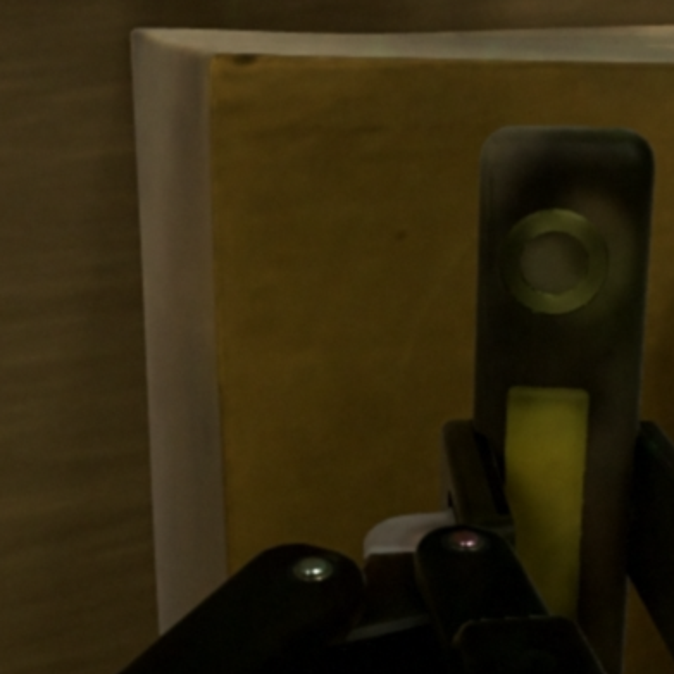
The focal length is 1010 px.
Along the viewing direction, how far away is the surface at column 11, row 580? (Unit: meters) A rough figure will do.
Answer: Approximately 0.50 m.
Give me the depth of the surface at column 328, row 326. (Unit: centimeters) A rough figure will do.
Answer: Approximately 23 cm.
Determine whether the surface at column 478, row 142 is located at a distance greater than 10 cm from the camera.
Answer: Yes.
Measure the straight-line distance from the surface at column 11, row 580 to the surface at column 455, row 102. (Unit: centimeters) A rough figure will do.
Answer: Approximately 38 cm.
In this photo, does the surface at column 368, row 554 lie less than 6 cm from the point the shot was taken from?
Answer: No.
